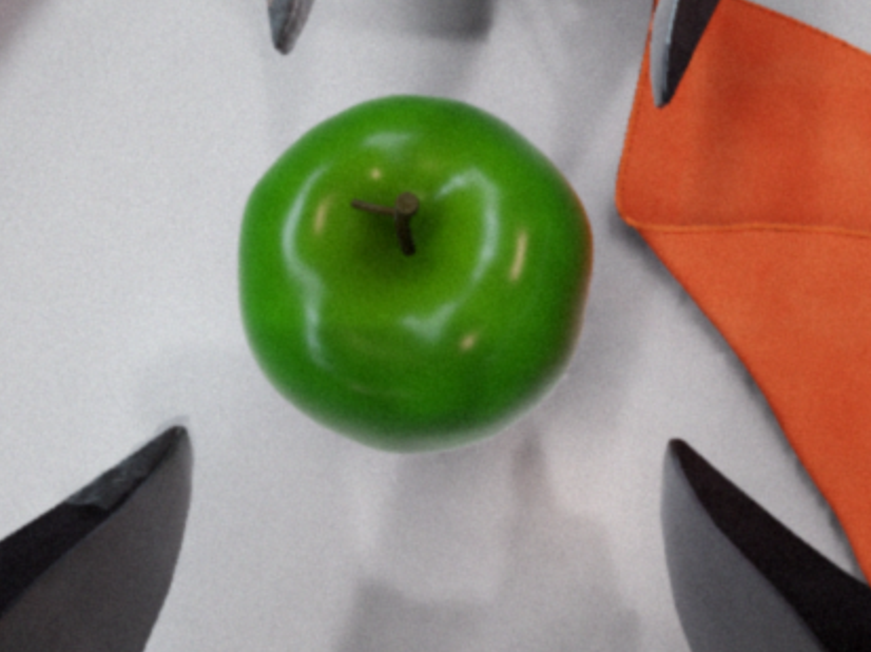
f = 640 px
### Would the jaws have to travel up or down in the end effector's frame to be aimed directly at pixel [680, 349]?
Down.

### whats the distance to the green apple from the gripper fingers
0.047 meters.

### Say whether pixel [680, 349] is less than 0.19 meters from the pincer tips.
Yes.

